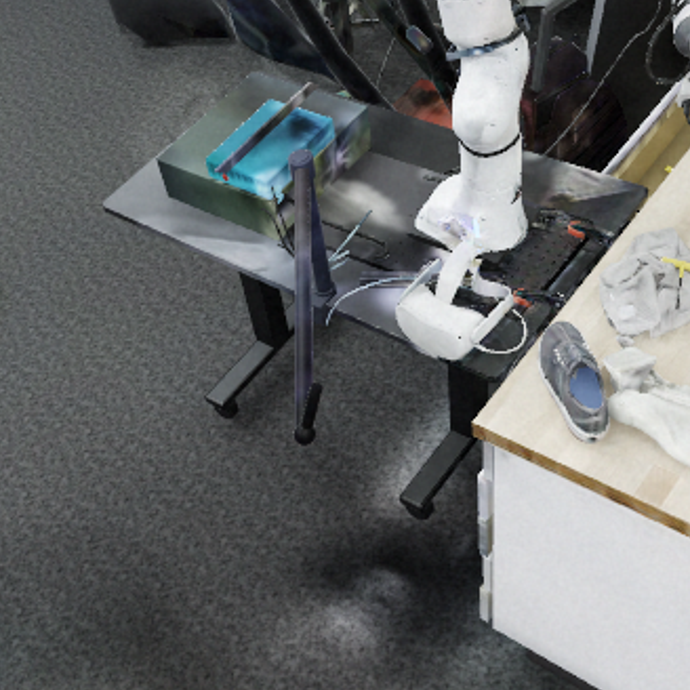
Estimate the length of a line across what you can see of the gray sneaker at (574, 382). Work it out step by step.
Actual size ≈ 9.3 cm
Edges: (550, 395), (599, 370)
Size in pixels = sqrt((599 - 550)^2 + (395 - 370)^2) = 55 px
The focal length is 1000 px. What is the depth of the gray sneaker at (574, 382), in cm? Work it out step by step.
Distance from the camera = focal length * actual size / size in pixels = 1000 * 9.3 / 55 = 169.1 cm
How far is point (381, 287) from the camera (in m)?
2.023
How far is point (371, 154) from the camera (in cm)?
226.9
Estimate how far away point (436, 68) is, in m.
3.547
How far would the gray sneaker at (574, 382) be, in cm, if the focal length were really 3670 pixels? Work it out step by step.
Distance from the camera = focal length * actual size / size in pixels = 3670 * 9.3 / 55 = 620.6 cm
